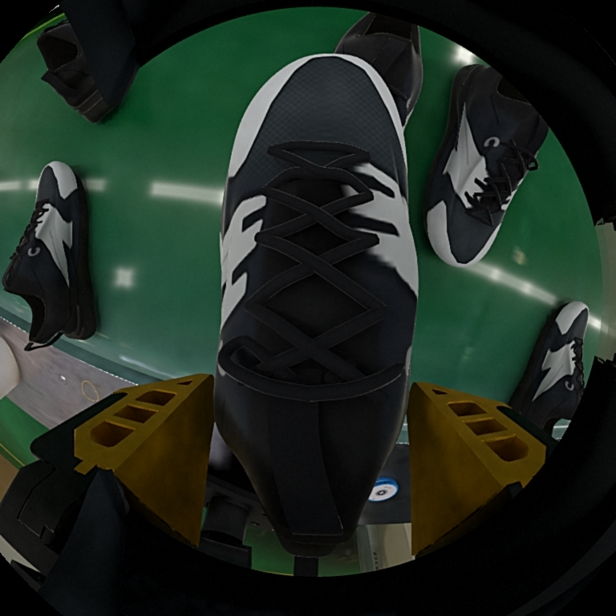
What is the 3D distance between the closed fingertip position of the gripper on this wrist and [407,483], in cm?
36.2

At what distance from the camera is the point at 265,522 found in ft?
1.087

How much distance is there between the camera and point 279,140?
0.266 feet

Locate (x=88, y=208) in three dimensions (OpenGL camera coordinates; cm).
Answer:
(-26.2, 11.8, -23.4)

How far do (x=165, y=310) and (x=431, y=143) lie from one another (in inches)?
13.03

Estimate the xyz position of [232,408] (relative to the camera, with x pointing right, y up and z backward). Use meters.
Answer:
(-0.020, -0.026, -0.066)

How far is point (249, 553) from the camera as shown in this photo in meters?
0.242

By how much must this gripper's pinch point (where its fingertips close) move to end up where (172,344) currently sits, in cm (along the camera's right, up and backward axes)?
(-16.0, -1.2, -18.9)

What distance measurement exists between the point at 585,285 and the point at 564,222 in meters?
0.117

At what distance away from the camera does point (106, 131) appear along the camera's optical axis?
0.671ft

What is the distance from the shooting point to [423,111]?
0.668ft

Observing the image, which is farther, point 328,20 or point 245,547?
point 245,547

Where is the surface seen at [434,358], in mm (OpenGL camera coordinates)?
(147, -58, -288)

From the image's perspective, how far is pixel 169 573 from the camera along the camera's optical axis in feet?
0.029

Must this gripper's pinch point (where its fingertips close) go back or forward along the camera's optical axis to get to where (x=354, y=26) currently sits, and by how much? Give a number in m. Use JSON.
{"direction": "forward", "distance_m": 0.025}

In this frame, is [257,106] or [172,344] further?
[172,344]

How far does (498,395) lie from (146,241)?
49.2 centimetres

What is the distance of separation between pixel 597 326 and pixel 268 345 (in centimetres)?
55.5

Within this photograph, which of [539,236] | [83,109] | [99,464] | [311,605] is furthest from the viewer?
[539,236]

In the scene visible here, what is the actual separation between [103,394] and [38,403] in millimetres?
242

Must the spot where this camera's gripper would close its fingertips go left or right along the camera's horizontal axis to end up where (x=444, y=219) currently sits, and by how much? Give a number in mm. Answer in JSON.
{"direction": "right", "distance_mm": 113}

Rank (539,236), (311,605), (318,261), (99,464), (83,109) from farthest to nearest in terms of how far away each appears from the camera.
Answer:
(539,236), (83,109), (318,261), (99,464), (311,605)

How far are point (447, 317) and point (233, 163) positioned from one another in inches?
10.47

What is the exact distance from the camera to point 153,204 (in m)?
0.236

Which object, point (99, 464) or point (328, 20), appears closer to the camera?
point (99, 464)

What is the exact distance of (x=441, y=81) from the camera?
7.44 inches

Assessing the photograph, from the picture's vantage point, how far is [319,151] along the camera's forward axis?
78mm
